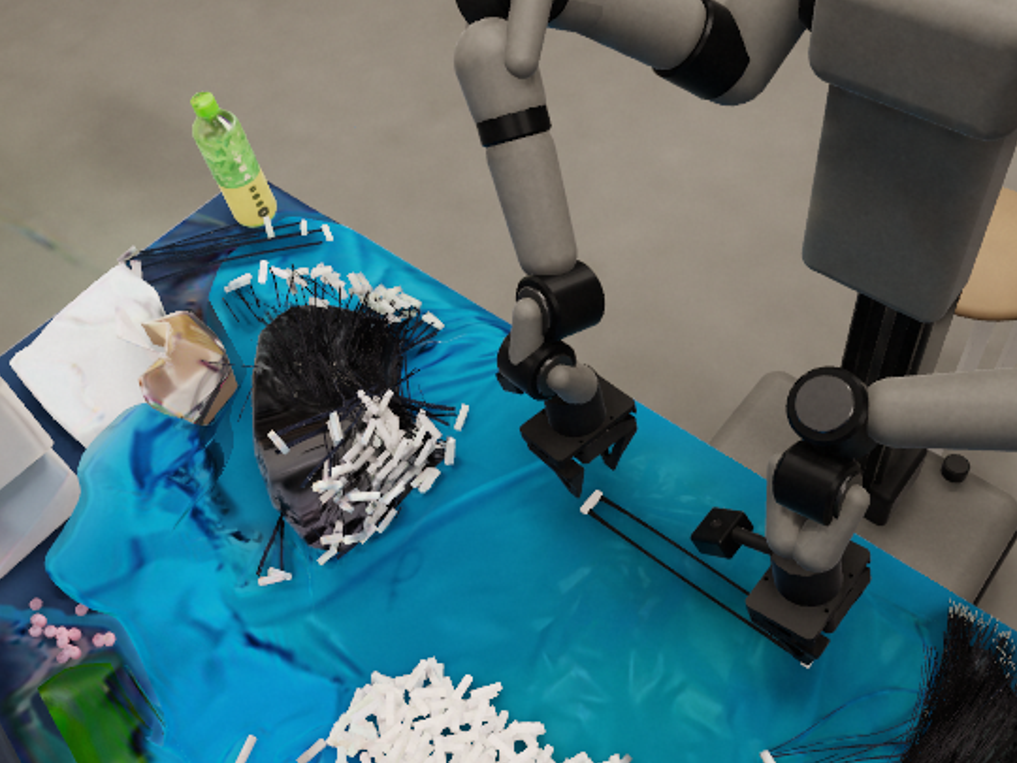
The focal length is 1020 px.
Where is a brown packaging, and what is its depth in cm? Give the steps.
Position in the image: (181, 328)
Edges: (139, 385), (227, 356)
Size in the image = sqrt((227 - 139)^2 + (385 - 356)^2) = 93 px
Physical size: about 10.5 cm
Distance from the camera = focal length * physical size / size in the image = 1020 * 10.5 / 93 = 115.2 cm
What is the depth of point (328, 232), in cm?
140.1
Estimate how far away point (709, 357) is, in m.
2.126
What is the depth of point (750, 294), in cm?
222.3
